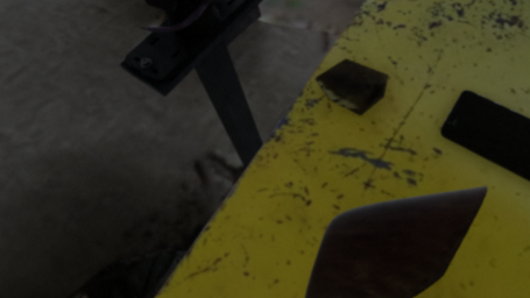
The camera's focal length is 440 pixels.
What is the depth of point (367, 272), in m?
0.295
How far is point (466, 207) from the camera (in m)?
0.317
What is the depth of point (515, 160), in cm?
47.5
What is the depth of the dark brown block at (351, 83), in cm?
53.2
